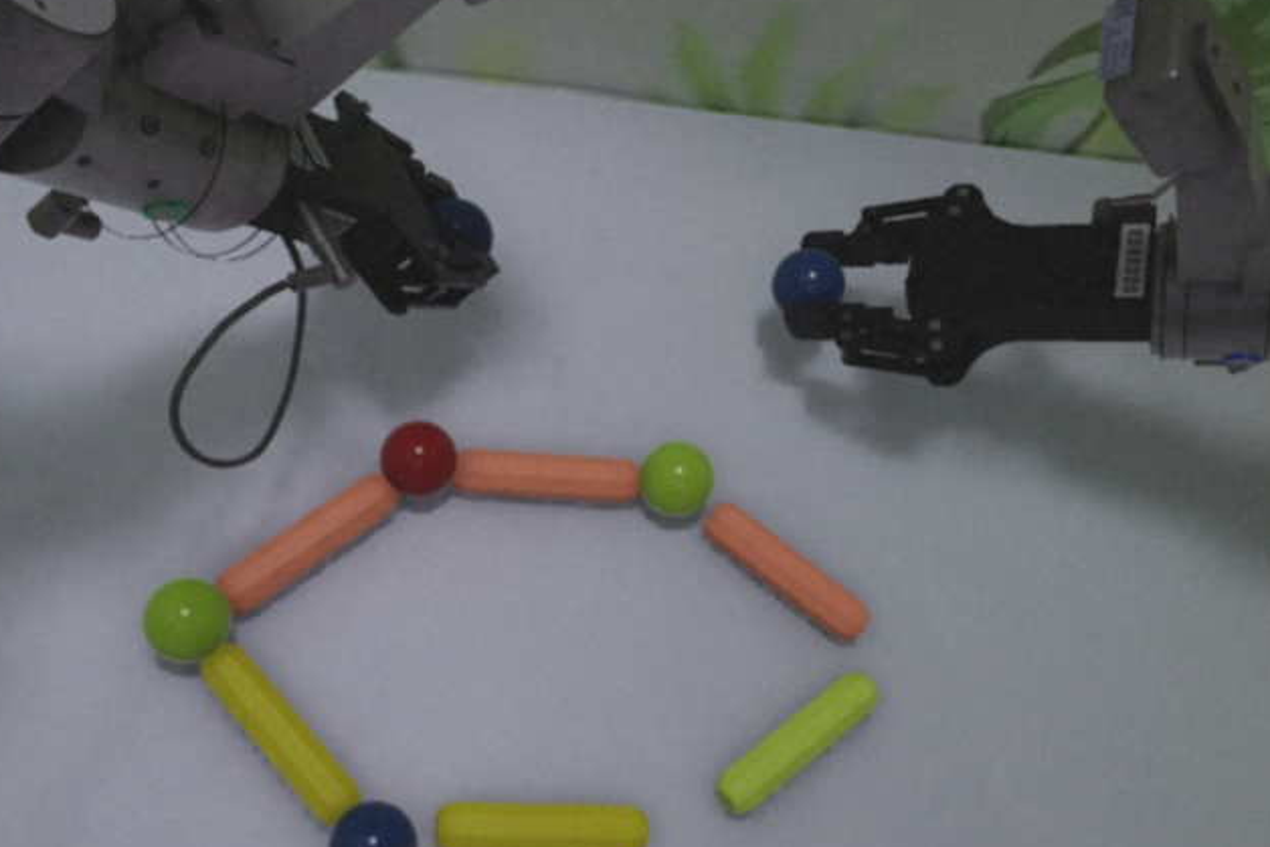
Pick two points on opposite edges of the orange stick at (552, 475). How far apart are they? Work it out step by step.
True size ≈ 8.1 cm
Opposite edges: (457, 470), (638, 481)
Size in pixels = √((638 - 457)² + (481 - 470)²) = 181 px
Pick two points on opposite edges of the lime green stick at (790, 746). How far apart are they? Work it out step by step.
True size ≈ 8.5 cm
Opposite edges: (722, 803), (871, 679)
Size in pixels = √((871 - 722)² + (803 - 679)²) = 194 px
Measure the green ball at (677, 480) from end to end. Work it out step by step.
True size ≈ 3.3 cm
Opposite edges: (649, 451), (702, 505)
Size in pixels = √((702 - 649)² + (505 - 451)²) = 76 px
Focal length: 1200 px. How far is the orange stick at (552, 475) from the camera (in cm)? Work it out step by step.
Depth = focal length × true size / size in pixels = 1200 × 8.1 / 181 = 53.7 cm
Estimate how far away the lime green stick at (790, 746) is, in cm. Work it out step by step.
Depth = focal length × true size / size in pixels = 1200 × 8.5 / 194 = 52.6 cm
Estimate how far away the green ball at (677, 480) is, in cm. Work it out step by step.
Depth = focal length × true size / size in pixels = 1200 × 3.3 / 76 = 52.1 cm
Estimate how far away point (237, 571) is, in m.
0.485
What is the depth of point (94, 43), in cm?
27.6
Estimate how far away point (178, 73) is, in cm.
32.7
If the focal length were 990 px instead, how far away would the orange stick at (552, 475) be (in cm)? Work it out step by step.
Depth = focal length × true size / size in pixels = 990 × 8.1 / 181 = 44.3 cm
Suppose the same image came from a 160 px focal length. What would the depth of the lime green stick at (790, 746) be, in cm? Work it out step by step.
Depth = focal length × true size / size in pixels = 160 × 8.5 / 194 = 7.0 cm
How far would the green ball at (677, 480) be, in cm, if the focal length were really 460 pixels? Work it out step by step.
Depth = focal length × true size / size in pixels = 460 × 3.3 / 76 = 20.0 cm
